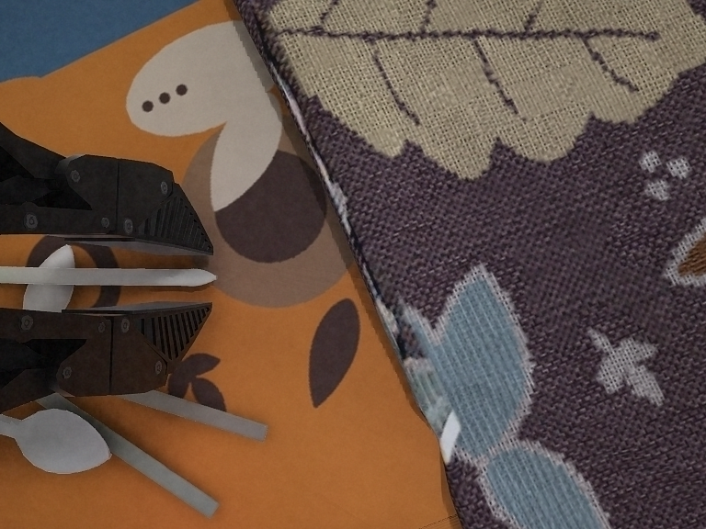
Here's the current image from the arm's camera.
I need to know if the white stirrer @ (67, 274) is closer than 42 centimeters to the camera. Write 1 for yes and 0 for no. 1
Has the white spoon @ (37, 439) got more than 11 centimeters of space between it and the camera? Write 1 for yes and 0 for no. 1
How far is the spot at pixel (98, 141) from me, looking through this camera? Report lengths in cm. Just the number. 22.5
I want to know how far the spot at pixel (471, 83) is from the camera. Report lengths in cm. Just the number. 20.8
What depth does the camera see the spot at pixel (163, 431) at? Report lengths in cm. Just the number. 21.6
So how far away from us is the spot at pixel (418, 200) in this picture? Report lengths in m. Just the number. 0.204
